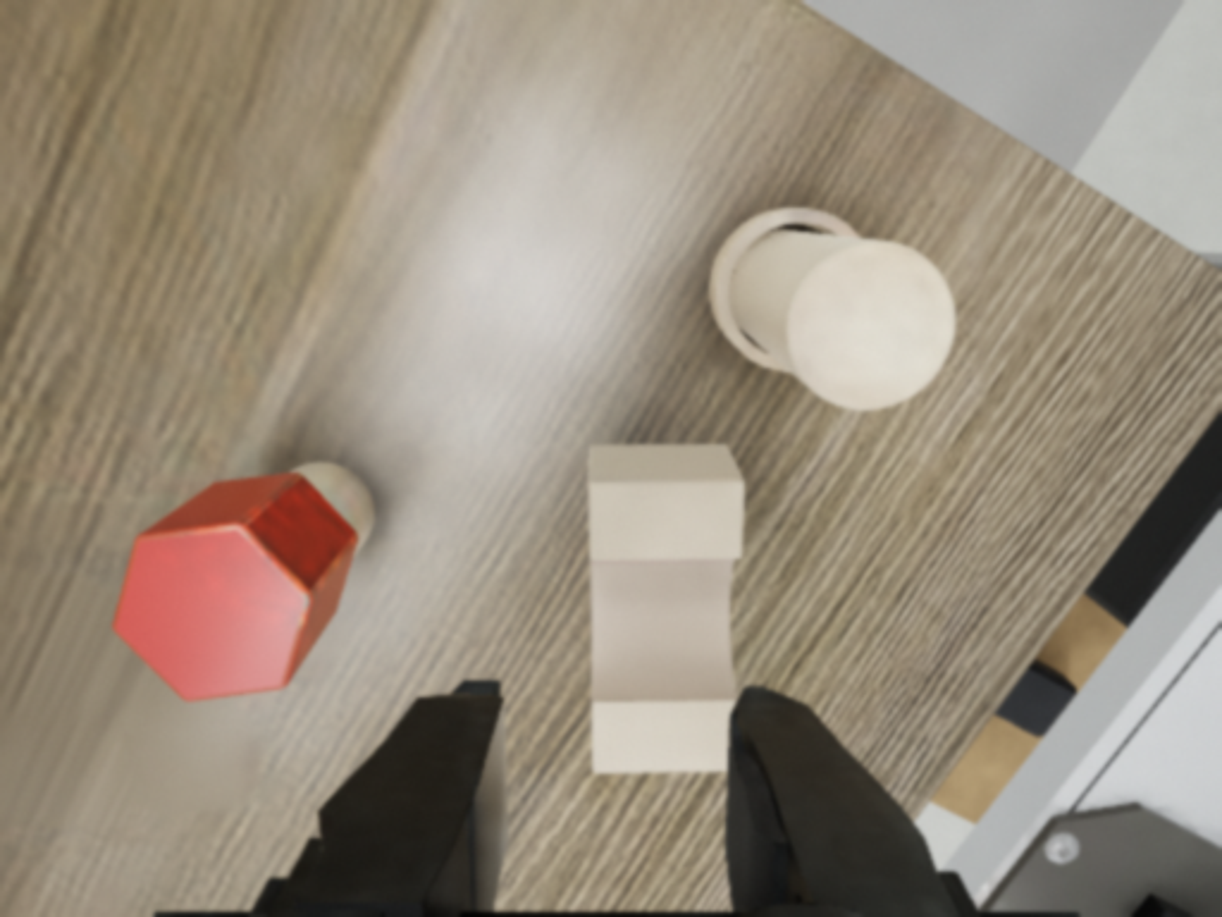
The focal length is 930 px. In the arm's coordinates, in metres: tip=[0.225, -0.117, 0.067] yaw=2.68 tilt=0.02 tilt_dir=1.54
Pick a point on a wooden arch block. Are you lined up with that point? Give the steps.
Wooden arch block: pixel (647, 533)
Where the gripper would land: (612, 603)
Error right in the image ≈ 0.007 m
Error up in the image ≈ 0.020 m
Image right, in the arm's axes = (cos(yaw), sin(yaw)) = (cos(2.68), sin(2.68)) = (-0.895, 0.445)
Image up, in the arm's axes = (-sin(yaw), cos(yaw)) = (-0.445, -0.895)
Move = error right * image right + error up * image up = 0.007 * (-0.895, 0.445) + 0.020 * (-0.445, -0.895) = (-0.015, -0.015) m
Target = tip + move = (0.225, -0.117) + (-0.015, -0.015) = (0.210, -0.132) m
Distance to move = sqrt((-0.015)^2 + (-0.015)^2) = 0.021 m
Lined up (within 0.02 m)? 0.021 >= 0.02, so no
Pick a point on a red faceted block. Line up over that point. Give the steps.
Red faceted block: pixel (280, 540)
Where the gripper would land: (612, 603)
Error right in the image ≈ -0.071 m
Error up in the image ≈ 0.010 m
Image right, in the arm's axes = (cos(yaw), sin(yaw)) = (cos(2.68), sin(2.68)) = (-0.895, 0.445)
Image up, in the arm's axes = (-sin(yaw), cos(yaw)) = (-0.445, -0.895)
Move = error right * image right + error up * image up = -0.071 * (-0.895, 0.445) + 0.010 * (-0.445, -0.895) = (0.059, -0.041) m
Target = tip + move = (0.225, -0.117) + (0.059, -0.041) = (0.284, -0.158) m
Distance to move = sqrt(0.059^2 + (-0.041)^2) = 0.072 m
Already lined up (within 0.02 m)? 0.072 >= 0.02, so no
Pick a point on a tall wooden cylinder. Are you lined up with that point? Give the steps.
Tall wooden cylinder: pixel (889, 309)
Where the gripper would land: (612, 603)
Error right in the image ≈ 0.047 m
Error up in the image ≈ 0.063 m
Image right, in the arm's axes = (cos(yaw), sin(yaw)) = (cos(2.68), sin(2.68)) = (-0.895, 0.445)
Image up, in the arm's axes = (-sin(yaw), cos(yaw)) = (-0.445, -0.895)
Move = error right * image right + error up * image up = 0.047 * (-0.895, 0.445) + 0.063 * (-0.445, -0.895) = (-0.070, -0.035) m
Target = tip + move = (0.225, -0.117) + (-0.070, -0.035) = (0.155, -0.152) m
Distance to move = sqrt((-0.070)^2 + (-0.035)^2) = 0.078 m
Lined up (within 0.02 m)? 0.078 >= 0.02, so no
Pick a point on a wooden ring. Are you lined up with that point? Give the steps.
Wooden ring: pixel (764, 225)
Where the gripper would land: (612, 603)
Error right in the image ≈ 0.038 m
Error up in the image ≈ 0.076 m
Image right, in the arm's axes = (cos(yaw), sin(yaw)) = (cos(2.68), sin(2.68)) = (-0.895, 0.445)
Image up, in the arm's axes = (-sin(yaw), cos(yaw)) = (-0.445, -0.895)
Move = error right * image right + error up * image up = 0.038 * (-0.895, 0.445) + 0.076 * (-0.445, -0.895) = (-0.068, -0.051) m
Target = tip + move = (0.225, -0.117) + (-0.068, -0.051) = (0.157, -0.168) m
Distance to move = sqrt((-0.068)^2 + (-0.051)^2) = 0.085 m
Lined up (within 0.02 m)? 0.085 >= 0.02, so no
